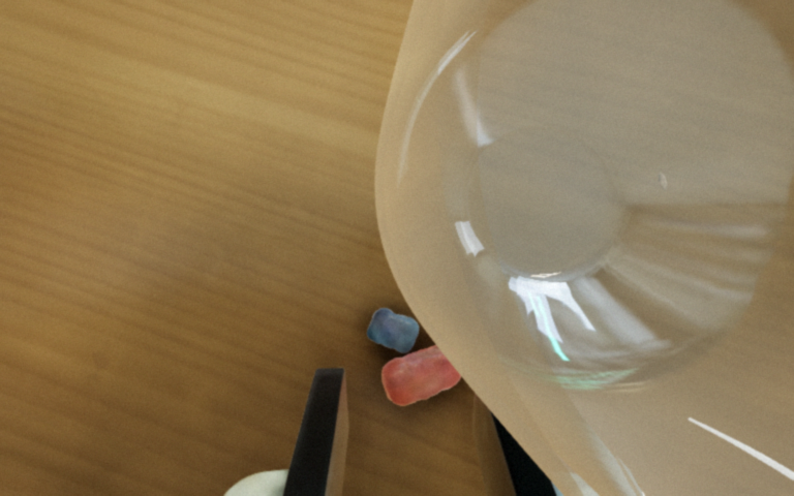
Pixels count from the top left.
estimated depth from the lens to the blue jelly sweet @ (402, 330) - 118 millimetres
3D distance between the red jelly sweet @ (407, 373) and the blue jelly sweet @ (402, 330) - 14 millimetres
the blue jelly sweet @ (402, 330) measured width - 11 millimetres
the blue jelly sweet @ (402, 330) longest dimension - 15 millimetres
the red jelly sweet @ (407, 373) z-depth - 108 millimetres
